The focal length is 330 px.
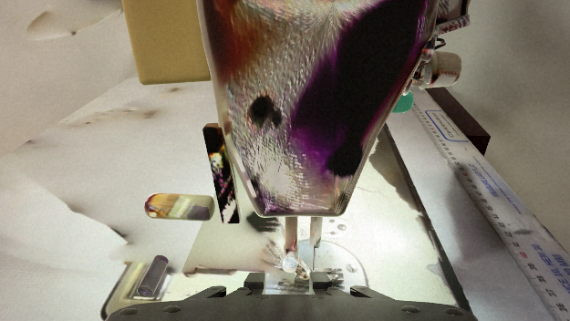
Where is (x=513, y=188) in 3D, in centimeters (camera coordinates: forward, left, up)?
(74.9, -51.4, -6.3)

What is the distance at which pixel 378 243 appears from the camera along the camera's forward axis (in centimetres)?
23.4

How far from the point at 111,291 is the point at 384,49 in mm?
201

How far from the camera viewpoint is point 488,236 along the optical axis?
241 millimetres

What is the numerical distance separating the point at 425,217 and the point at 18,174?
14.41 inches

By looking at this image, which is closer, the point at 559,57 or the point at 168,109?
the point at 168,109

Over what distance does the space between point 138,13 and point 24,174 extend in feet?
0.846

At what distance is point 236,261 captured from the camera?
220 millimetres

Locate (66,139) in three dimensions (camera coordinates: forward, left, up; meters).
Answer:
(0.373, 0.247, 0.023)

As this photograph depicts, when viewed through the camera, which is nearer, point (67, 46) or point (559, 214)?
point (67, 46)

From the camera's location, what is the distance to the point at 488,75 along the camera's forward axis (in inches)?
24.93

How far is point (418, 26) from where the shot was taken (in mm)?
110

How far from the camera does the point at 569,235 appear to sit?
795mm

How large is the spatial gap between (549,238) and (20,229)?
1.272 feet

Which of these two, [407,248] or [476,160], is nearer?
[407,248]

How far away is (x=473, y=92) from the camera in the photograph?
65.3 cm

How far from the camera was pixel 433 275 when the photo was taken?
0.210 metres
